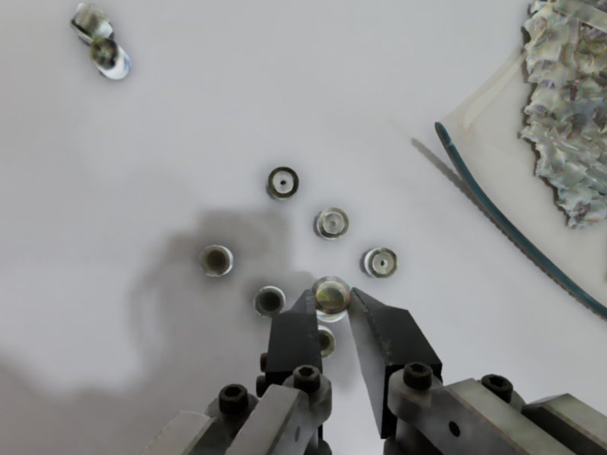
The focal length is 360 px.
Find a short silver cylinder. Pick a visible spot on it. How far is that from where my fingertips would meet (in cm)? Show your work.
Where the fingertips would meet: pixel (329, 294), depth ≈ 13.8 cm
Short silver cylinder: pixel (328, 291), depth ≈ 13.5 cm
Forward = object depth - fingertip depth = 13.5 - 13.8 = -0.3 cm
Right of the fingertips ≈ 0.0 cm
Down from the fingertips ≈ -0.1 cm
Total distance = sqrt(forward^2 + right^2 + down^2) = sqrt((-0.3)^2 + 0.0^2 + (-0.1)^2) = 0.3 cm
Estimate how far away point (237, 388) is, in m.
0.064
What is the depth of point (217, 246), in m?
0.171
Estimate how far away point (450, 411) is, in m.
0.056
